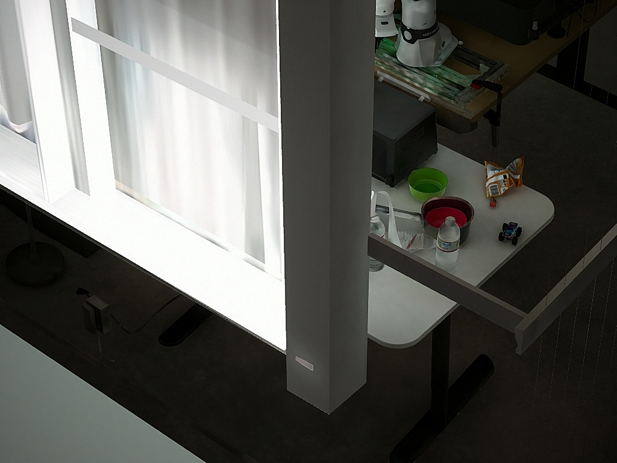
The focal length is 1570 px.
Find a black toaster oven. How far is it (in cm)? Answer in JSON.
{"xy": [396, 152], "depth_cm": 462.4}
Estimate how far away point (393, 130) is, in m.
4.620
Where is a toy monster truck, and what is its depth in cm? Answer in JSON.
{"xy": [506, 229], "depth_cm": 453.3}
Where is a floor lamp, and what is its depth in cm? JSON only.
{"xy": [31, 269], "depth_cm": 552.3}
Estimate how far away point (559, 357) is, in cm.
523.9
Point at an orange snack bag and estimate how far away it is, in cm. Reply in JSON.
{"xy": [499, 186], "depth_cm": 469.9}
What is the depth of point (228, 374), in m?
5.188
